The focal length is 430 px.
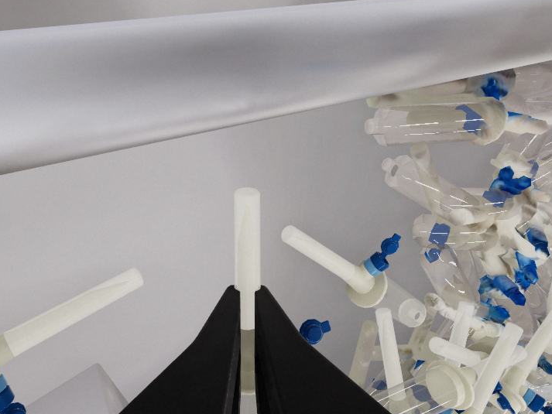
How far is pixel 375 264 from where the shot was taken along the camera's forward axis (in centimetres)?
16.7

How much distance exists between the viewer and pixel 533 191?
191 millimetres

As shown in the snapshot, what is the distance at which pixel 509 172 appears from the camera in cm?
18.6

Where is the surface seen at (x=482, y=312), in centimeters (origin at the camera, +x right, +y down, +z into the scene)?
(9.6, 4.8, 20.6)

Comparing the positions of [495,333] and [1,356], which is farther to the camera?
[495,333]

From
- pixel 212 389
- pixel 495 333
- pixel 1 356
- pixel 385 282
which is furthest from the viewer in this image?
pixel 495 333

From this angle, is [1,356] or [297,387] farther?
[1,356]

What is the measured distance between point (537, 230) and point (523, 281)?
0.025 meters

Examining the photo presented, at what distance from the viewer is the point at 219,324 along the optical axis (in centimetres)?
8.6

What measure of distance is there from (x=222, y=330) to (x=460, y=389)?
0.123 metres

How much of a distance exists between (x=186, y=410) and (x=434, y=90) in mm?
137

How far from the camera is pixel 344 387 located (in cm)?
6.4

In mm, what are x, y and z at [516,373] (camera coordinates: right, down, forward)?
(106, 73, 199)

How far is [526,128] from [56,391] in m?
0.181

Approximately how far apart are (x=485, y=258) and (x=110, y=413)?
166mm

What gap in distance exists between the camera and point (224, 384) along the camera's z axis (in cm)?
6.4

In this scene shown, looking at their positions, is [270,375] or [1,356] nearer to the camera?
[270,375]

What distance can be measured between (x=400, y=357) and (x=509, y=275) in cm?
6.6

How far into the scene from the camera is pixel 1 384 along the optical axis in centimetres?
10.5

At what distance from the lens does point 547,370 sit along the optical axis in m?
0.242

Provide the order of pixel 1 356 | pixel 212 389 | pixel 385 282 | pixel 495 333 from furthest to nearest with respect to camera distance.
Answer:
pixel 495 333
pixel 385 282
pixel 1 356
pixel 212 389

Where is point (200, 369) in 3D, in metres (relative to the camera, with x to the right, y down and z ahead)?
(-0.012, 0.026, 0.069)

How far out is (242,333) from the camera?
11.1cm
